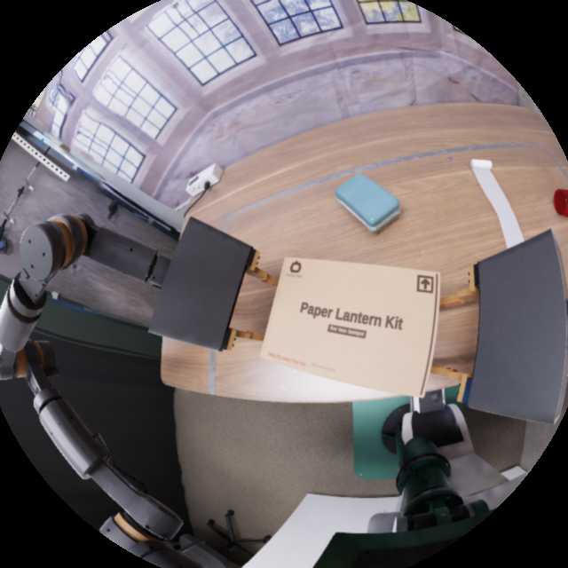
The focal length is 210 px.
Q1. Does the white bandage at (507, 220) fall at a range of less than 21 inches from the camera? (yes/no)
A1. yes

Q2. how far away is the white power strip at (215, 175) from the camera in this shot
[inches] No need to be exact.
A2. The camera is 25 inches from the white power strip at (215, 175).

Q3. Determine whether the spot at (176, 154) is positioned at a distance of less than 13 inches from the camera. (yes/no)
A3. no

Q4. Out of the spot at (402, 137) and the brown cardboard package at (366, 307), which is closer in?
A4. The brown cardboard package at (366, 307) is closer to the camera.

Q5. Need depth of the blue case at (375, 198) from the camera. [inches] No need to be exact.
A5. It's 13 inches away.

